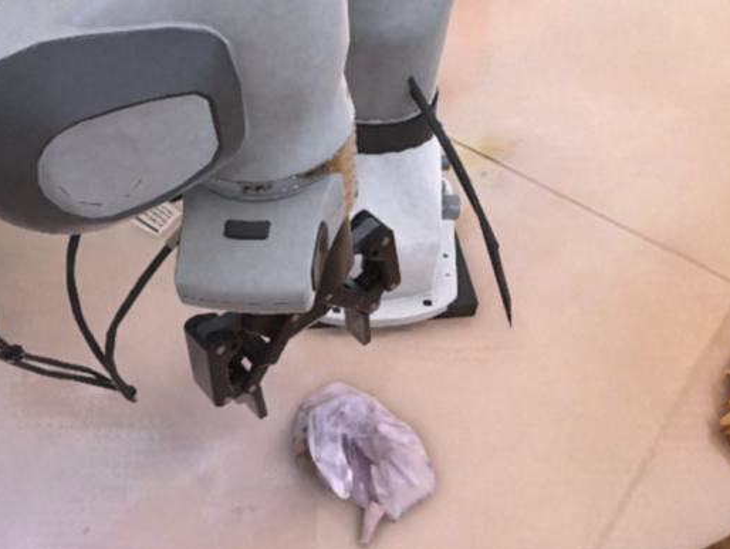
The crumpled rag at (395, 457) sits 569 mm from the camera.
Between the spot at (374, 489) and the spot at (289, 81), the lens is nearest to the spot at (289, 81).
The camera sees the spot at (636, 178) at a depth of 825 mm.
